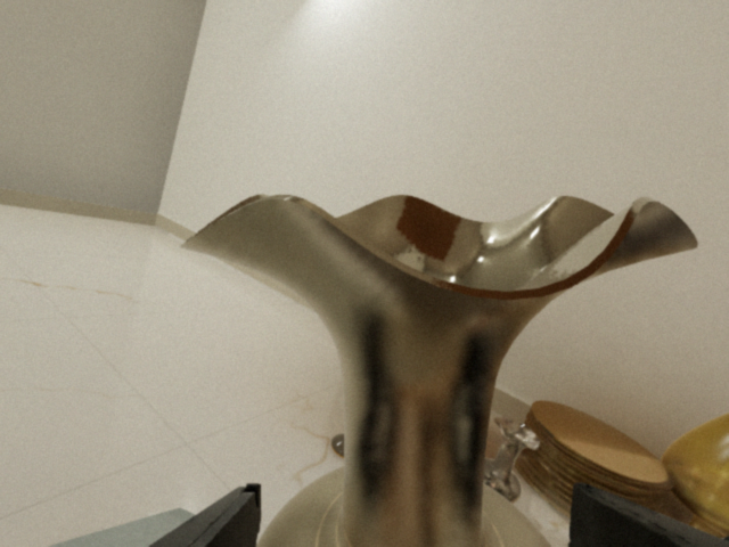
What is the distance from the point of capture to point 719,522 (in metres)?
0.79

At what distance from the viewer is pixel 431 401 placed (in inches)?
2.38

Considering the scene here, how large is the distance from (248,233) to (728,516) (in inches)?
47.25

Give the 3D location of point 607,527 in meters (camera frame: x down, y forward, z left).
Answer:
(0.049, 0.069, -0.047)

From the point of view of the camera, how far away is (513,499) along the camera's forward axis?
1.972 ft

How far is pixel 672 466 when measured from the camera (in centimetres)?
88.6

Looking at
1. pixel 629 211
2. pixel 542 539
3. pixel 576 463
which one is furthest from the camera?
pixel 576 463

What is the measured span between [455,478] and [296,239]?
0.05 meters

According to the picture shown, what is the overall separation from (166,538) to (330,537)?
0.134 ft

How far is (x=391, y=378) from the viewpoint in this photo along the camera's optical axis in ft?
0.20

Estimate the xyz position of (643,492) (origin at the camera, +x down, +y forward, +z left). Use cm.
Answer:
(49.1, 80.4, -62.4)

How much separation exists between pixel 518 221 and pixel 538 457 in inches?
40.88

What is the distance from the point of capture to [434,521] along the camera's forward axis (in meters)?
0.07

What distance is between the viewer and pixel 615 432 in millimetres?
1019

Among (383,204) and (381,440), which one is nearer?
(381,440)

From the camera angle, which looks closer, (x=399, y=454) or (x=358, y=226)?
(x=399, y=454)

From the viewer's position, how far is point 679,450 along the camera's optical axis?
35.19 inches
